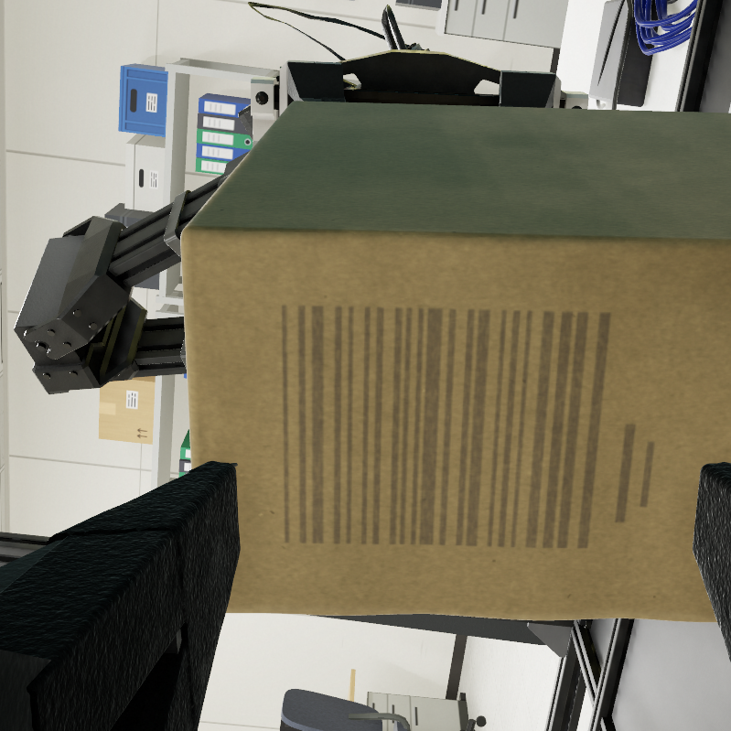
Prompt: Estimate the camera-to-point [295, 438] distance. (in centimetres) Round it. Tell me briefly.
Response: It's about 18 cm away.

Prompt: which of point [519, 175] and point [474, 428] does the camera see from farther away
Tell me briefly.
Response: Point [519, 175] is further.

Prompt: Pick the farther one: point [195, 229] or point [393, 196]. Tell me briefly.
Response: Point [393, 196] lies farther out.

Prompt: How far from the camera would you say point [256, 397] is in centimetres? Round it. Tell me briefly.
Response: About 18 cm.

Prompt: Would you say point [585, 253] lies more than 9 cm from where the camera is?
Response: yes

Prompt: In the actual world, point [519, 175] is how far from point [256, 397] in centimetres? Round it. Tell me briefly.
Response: Roughly 8 cm in a straight line.

